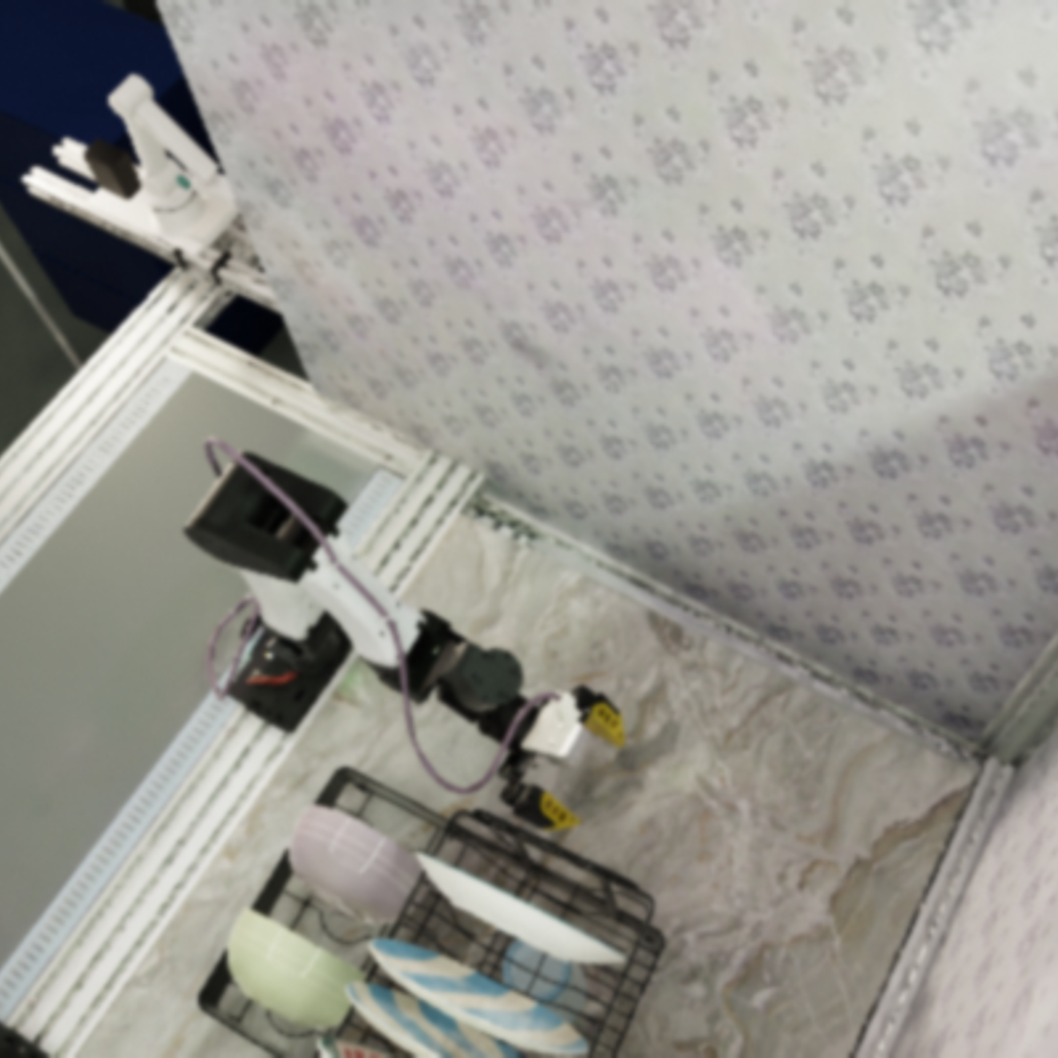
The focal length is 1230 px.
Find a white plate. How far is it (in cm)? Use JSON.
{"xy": [511, 908], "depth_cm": 97.7}
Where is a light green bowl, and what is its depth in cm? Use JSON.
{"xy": [305, 969], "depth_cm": 117.2}
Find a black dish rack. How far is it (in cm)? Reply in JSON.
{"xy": [651, 932], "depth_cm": 127.3}
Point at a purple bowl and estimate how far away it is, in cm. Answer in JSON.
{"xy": [376, 890], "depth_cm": 122.5}
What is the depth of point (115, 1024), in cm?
131.4
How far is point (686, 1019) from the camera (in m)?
1.29
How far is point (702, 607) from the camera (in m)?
1.56
